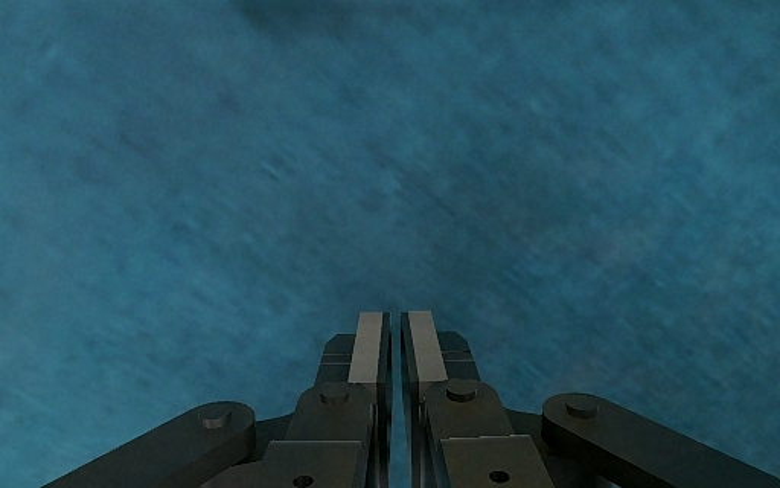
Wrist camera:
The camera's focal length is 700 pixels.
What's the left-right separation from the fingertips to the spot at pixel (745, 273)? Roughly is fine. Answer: That's 9 cm right.
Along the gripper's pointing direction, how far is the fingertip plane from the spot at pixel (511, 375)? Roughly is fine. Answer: Approximately 3 cm.
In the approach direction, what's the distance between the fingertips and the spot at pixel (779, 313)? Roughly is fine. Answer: 3 cm along the approach axis.
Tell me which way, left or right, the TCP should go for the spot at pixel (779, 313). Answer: Going by the photo, right.
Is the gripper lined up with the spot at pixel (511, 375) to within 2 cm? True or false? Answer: False.
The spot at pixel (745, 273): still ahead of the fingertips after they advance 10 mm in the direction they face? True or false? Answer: True.
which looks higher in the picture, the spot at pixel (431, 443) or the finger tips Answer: The finger tips are higher in the picture.
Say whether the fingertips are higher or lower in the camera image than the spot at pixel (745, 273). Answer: In the camera image, the fingertips appear lower than the spot at pixel (745, 273).
